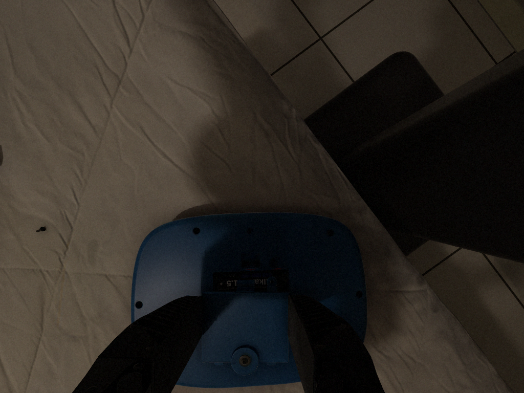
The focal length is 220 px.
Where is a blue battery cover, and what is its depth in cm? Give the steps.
Pixel: (226, 332)
Edges: (245, 280), (245, 375)
Size in the image = 375 - 280 = 95 px
True size ≈ 5.9 cm
Depth = focal length * true size / size in the image = 220 * 5.9 / 95 = 13.7 cm
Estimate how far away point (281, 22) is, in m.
0.840
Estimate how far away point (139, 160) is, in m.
0.196
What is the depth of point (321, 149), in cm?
21.8
